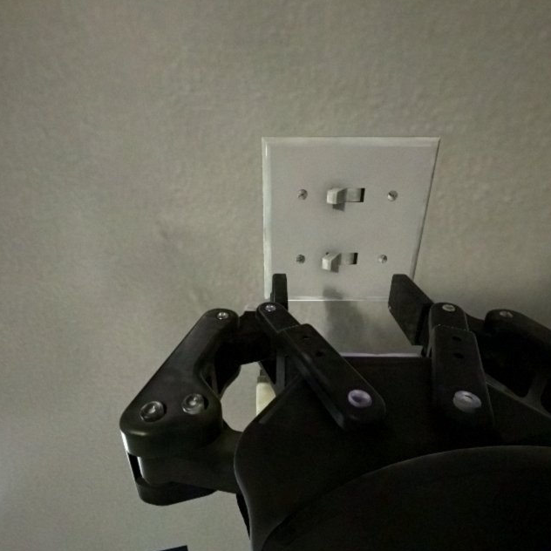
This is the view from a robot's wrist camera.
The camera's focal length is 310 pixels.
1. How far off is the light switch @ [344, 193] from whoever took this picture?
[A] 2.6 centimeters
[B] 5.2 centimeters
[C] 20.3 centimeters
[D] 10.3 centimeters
[C]
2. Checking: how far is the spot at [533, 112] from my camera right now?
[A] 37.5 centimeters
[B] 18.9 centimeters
[B]
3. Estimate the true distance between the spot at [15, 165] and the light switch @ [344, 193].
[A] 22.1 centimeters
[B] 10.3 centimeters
[A]
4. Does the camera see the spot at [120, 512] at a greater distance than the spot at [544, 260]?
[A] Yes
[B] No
[A]
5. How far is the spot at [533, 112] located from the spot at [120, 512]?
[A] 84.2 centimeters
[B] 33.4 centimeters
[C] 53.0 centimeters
[C]
